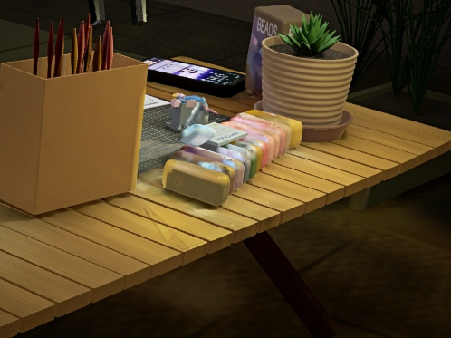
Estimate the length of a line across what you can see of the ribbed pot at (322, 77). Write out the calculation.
True size ≈ 11.8 cm
Edge pixels: (261, 56), (351, 80)
Size in the image = √((351 − 261)² + (80 − 56)²) = 93 px
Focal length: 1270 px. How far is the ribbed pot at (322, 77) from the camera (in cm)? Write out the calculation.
Distance = focal length × true size ÷ size in the image = 1270 × 11.8 ÷ 93 = 161.1 cm
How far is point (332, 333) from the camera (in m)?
1.700
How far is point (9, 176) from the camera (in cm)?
128.5
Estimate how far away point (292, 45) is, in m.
1.638
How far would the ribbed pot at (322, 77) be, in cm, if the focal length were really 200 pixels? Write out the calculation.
Distance = focal length × true size ÷ size in the image = 200 × 11.8 ÷ 93 = 25.4 cm
